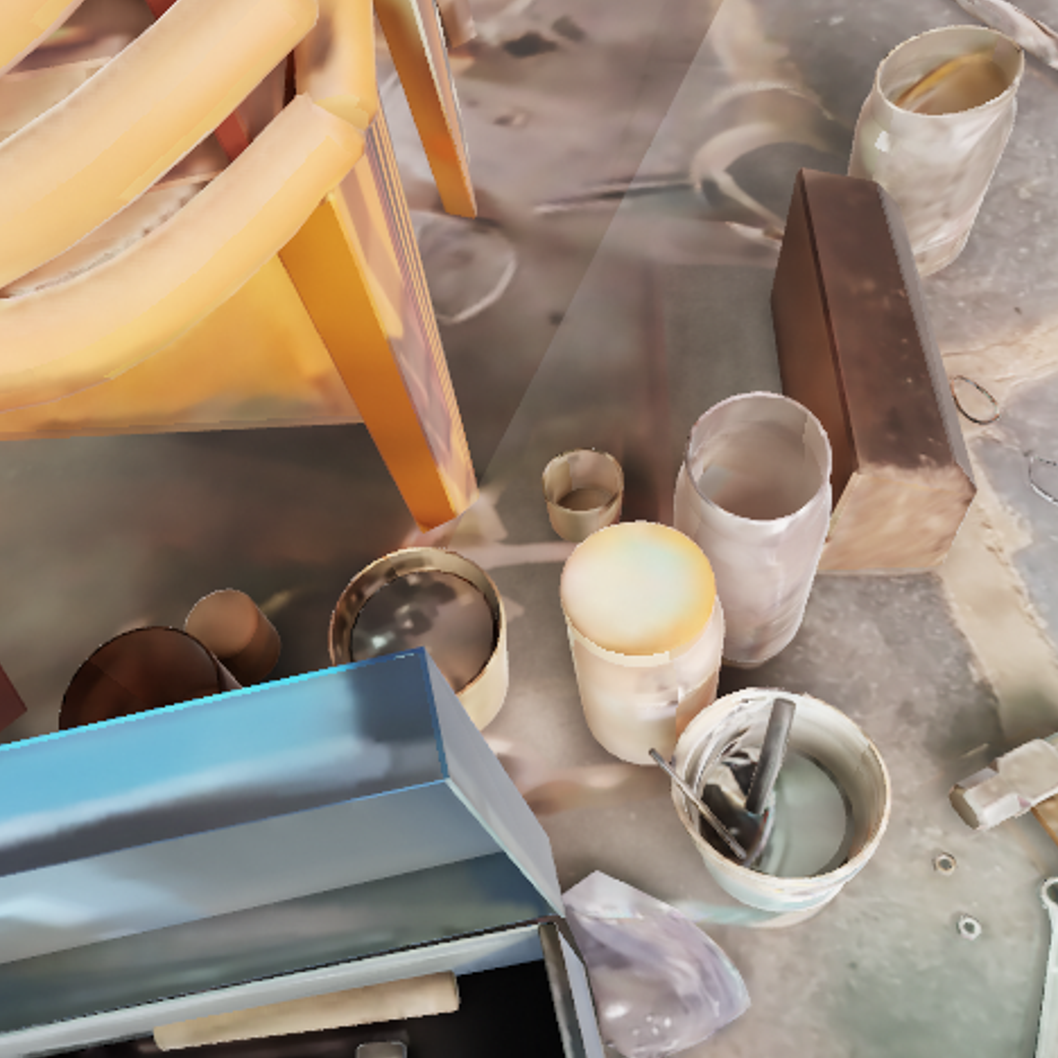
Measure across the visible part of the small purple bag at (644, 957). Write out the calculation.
True size ~ 7.9 cm
Edge pixels: (590, 983), (700, 931)
Apparent size = sqrt((700 - 590)**2 + (983 - 931)**2) = 122 px
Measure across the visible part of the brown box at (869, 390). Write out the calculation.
True size ~ 29.6 cm
Edge pixels: (827, 171), (904, 567)
Apparent size = sqrt((904 - 827)**2 + (567 - 171)**2) = 403 px
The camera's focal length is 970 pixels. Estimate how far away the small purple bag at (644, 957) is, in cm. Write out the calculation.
Distance = focal length * true size / apparent size = 970 * 7.9 / 122 = 62.8 cm
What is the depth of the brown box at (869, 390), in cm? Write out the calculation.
Distance = focal length * true size / apparent size = 970 * 29.6 / 403 = 71.2 cm
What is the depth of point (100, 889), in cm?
45.7
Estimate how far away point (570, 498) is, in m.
0.80
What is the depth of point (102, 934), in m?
0.54
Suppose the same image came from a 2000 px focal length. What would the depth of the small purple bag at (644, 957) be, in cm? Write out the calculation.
Distance = focal length * true size / apparent size = 2000 * 7.9 / 122 = 129.5 cm
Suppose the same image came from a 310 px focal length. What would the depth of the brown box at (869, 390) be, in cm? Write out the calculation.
Distance = focal length * true size / apparent size = 310 * 29.6 / 403 = 22.8 cm
